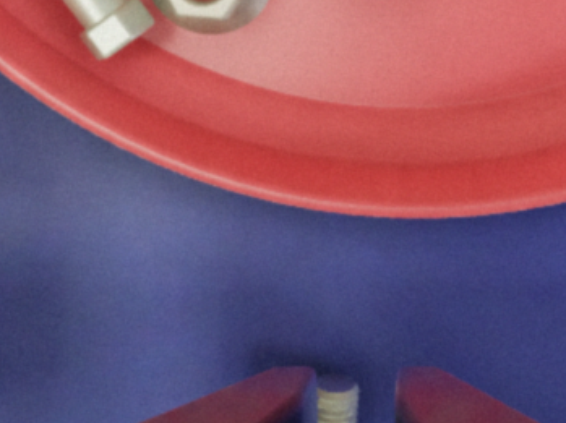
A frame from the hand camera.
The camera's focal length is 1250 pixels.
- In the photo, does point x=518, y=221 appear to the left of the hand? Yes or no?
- No.
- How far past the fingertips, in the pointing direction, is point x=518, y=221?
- 2.6 centimetres more.
